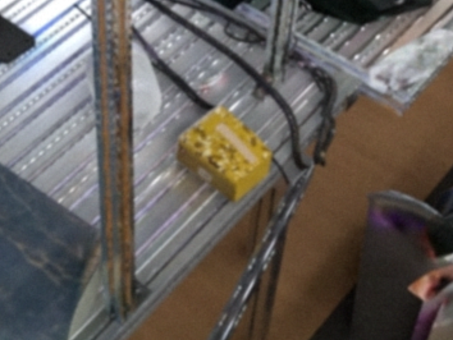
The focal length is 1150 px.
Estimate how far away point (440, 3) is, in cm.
203.9
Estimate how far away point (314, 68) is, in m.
1.820
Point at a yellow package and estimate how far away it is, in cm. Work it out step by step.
Position in the image: (219, 136)
Opposite edges: (193, 124), (254, 185)
Apparent span = sqrt((254 - 193)**2 + (185 - 124)**2) = 86 px
True span ~ 12.3 cm
Depth = focal length * true span / apparent span = 1150 * 12.3 / 86 = 164.5 cm
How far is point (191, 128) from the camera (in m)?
1.657
